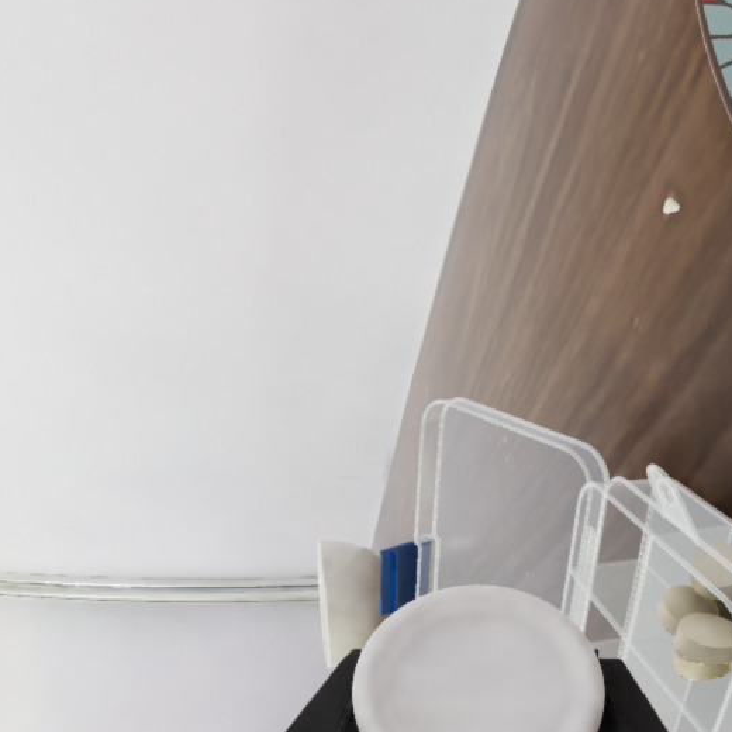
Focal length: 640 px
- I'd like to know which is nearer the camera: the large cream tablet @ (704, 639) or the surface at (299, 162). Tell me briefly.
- The large cream tablet @ (704, 639) is closest.
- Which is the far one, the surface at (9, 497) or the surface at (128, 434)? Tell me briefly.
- The surface at (9, 497) is farther.
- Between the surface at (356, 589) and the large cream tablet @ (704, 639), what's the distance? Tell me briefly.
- They're about 0.432 m apart.
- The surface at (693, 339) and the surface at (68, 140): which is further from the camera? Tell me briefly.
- The surface at (68, 140) is the farther one.
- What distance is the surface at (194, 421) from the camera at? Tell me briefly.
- Roughly 0.559 m from the viewpoint.
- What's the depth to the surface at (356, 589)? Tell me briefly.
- Around 0.494 m.
